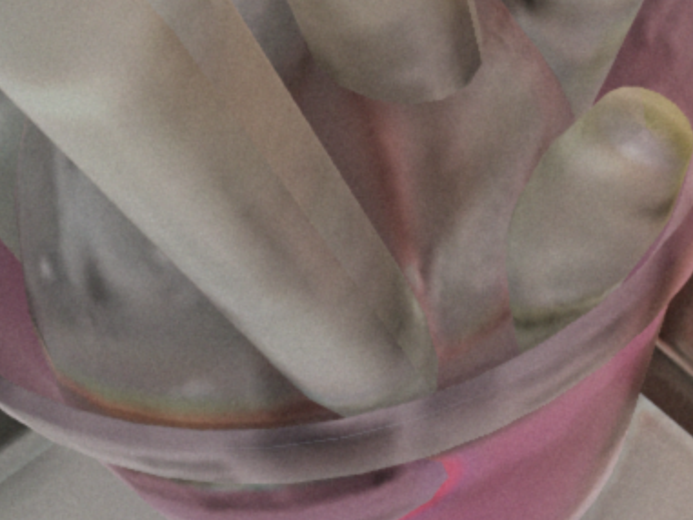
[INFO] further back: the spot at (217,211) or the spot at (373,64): the spot at (373,64)
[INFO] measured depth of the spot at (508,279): 171 mm
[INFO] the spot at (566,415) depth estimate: 189 mm
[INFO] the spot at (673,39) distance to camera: 209 mm
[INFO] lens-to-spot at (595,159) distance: 150 mm
